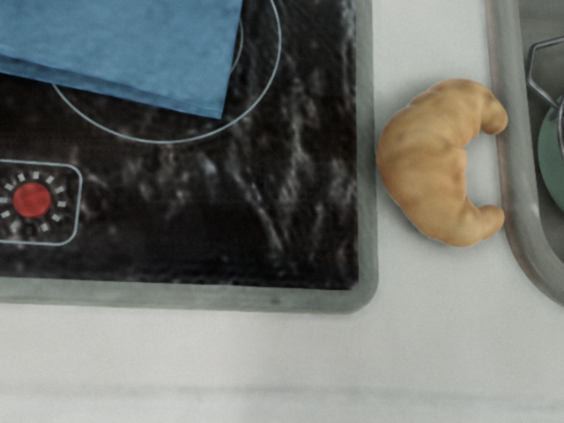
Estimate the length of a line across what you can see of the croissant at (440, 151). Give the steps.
Physical span ≈ 6.1 cm
Edges: (438, 240), (443, 80)
Span in the image = √((443 - 438)² + (240 - 80)²) = 160 px
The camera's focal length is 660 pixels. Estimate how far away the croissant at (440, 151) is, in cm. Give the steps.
Distance = focal length × physical span / span in the image = 660 × 6.1 / 160 = 25.2 cm
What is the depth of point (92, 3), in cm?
23.8
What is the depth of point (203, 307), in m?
0.222
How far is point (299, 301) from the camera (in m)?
0.226
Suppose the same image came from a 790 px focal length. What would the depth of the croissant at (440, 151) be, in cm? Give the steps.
Distance = focal length × physical span / span in the image = 790 × 6.1 / 160 = 30.1 cm
